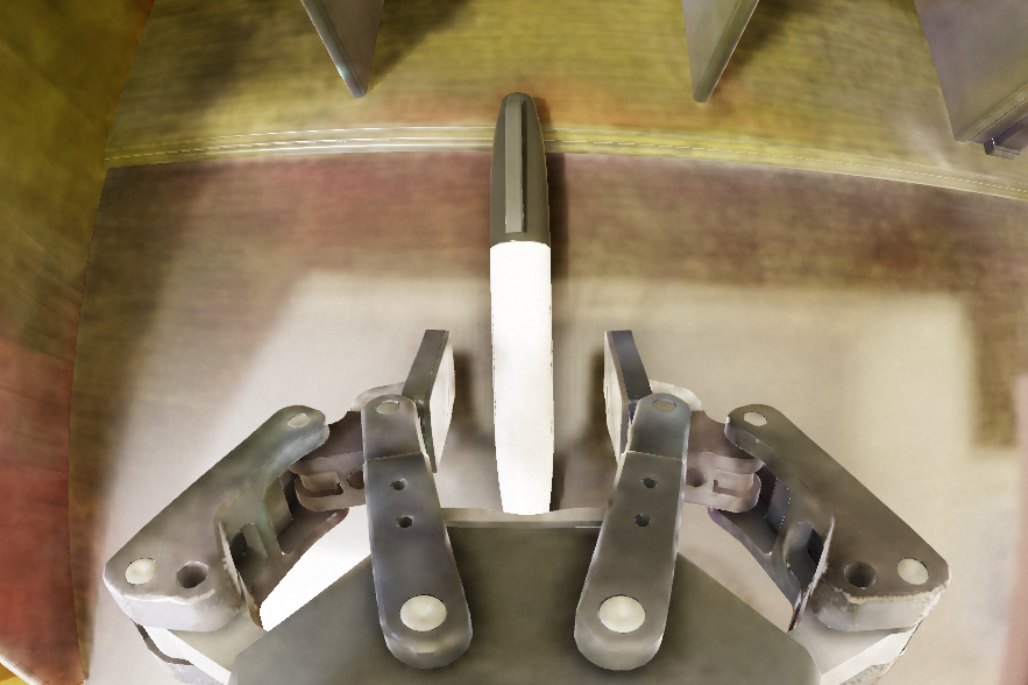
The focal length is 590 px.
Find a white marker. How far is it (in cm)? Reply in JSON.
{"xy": [527, 303], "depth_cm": 16.7}
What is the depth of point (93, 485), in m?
0.173
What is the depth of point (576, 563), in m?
0.083
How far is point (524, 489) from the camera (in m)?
0.159
